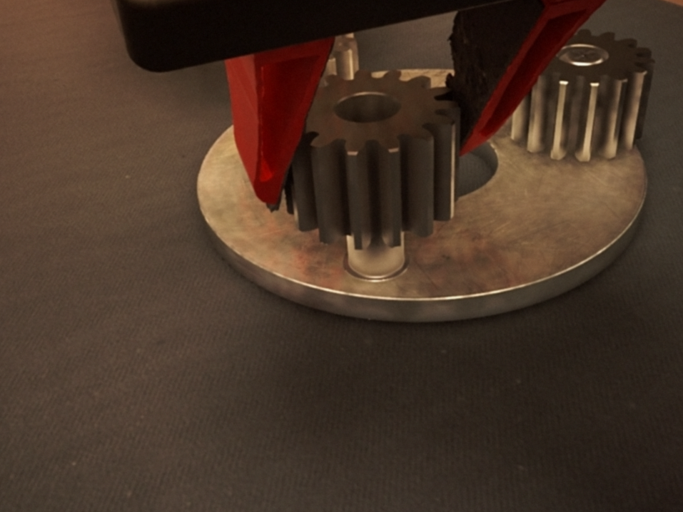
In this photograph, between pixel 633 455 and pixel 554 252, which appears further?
pixel 554 252

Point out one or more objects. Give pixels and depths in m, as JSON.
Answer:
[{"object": "silver planetary gear", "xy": [377, 171], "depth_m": 0.179}]

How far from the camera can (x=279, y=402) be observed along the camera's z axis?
0.611 feet

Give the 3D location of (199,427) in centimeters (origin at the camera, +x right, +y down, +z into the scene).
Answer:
(-3.2, 3.8, 18.2)

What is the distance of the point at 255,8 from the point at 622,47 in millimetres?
182

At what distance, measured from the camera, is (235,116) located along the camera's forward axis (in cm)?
17.4

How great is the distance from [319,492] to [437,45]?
0.232 m

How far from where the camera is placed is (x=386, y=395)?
0.186 metres

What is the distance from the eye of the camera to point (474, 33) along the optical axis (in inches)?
6.67

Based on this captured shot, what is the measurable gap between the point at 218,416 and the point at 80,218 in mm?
101

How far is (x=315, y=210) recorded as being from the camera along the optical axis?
0.191m

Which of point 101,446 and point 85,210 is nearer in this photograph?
point 101,446

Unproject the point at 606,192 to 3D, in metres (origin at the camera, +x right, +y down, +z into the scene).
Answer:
(0.076, -0.018, 0.233)

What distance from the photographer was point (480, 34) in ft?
0.549

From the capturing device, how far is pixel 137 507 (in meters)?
0.165

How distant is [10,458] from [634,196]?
0.175m

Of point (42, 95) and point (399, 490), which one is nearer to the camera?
point (399, 490)

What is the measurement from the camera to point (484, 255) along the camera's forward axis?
0.698 feet
